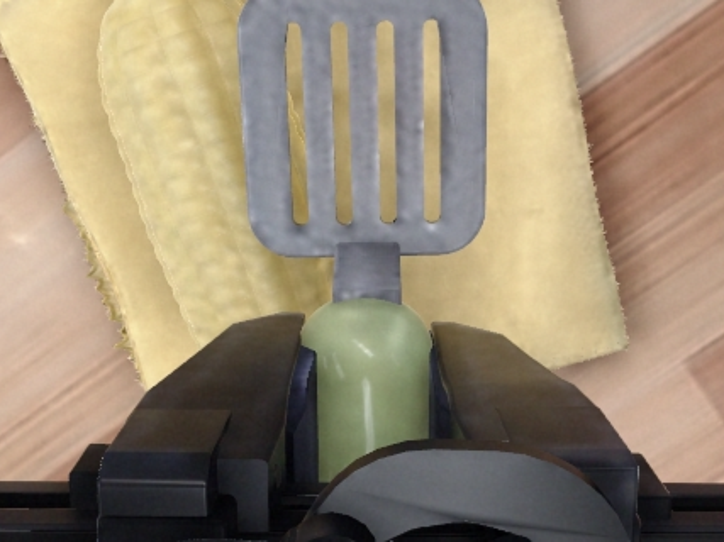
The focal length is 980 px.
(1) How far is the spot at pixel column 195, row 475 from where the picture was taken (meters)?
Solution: 0.088
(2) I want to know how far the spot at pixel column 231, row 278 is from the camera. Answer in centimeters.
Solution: 17.1
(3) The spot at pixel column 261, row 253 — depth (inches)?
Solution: 6.7
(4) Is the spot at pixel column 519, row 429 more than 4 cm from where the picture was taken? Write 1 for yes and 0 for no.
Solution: 1
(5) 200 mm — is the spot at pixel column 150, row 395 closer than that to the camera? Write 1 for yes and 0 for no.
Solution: 1
